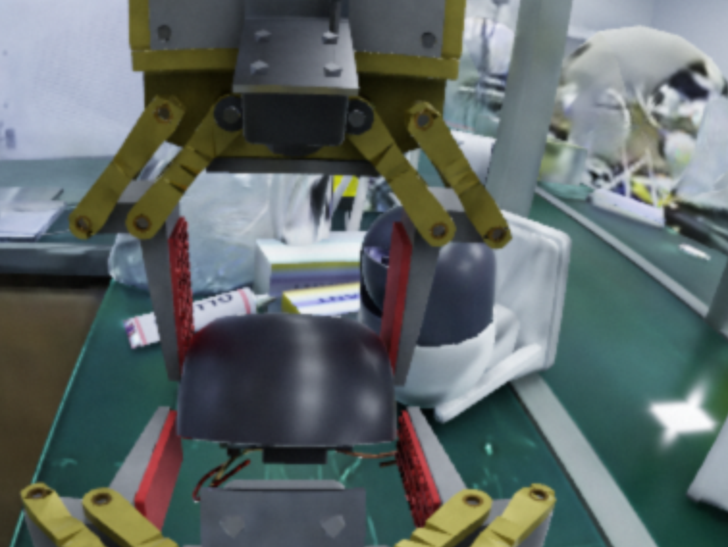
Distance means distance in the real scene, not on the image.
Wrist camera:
The spot at pixel 717,79 and the spot at pixel 174,20 are 1692 mm apart.
The spot at pixel 717,79 has a depth from the camera of 1345 mm.
Between the spot at pixel 572,474 and the spot at pixel 307,66, the object deeper in the scene is the spot at pixel 572,474.
The range offset of the spot at pixel 557,409 beyond the spot at pixel 174,20 is 361 mm.
